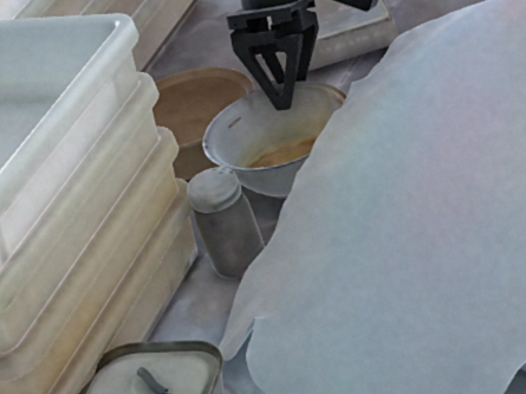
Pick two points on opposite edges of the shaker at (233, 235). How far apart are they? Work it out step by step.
Physical size ≈ 5.0 cm
Edges: (205, 247), (257, 227)
Apparent size = √((257 − 205)² + (247 − 227)²) = 56 px
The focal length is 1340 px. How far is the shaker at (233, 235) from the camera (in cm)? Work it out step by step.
Distance from the camera = focal length × physical size ÷ apparent size = 1340 × 5.0 ÷ 56 = 119.6 cm
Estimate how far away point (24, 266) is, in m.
0.98
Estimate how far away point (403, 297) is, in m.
1.04
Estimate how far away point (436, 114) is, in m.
1.15
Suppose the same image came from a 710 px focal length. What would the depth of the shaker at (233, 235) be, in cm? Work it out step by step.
Distance from the camera = focal length × physical size ÷ apparent size = 710 × 5.0 ÷ 56 = 63.4 cm
